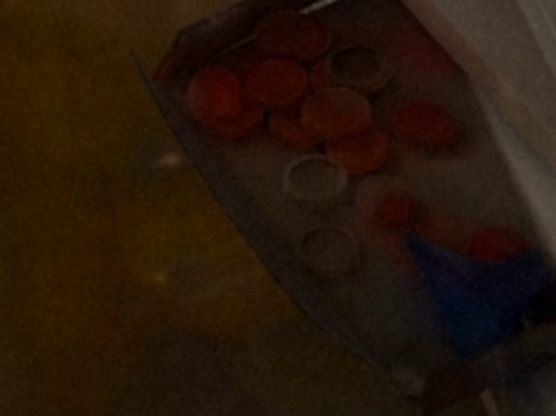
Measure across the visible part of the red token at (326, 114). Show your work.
Actual size ≈ 3.5 cm
Endpoints: (300, 114), (370, 114)
Size in the image = 370 - 300 = 70 px
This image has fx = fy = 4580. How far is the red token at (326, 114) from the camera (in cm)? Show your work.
Distance from the camera = focal length * actual size / size in the image = 4580 * 3.5 / 70 = 229.0 cm
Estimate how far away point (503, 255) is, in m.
2.227
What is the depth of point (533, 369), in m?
2.181
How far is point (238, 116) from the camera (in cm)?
231.1
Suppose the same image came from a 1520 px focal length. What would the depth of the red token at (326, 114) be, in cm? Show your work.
Distance from the camera = focal length * actual size / size in the image = 1520 * 3.5 / 70 = 76.0 cm
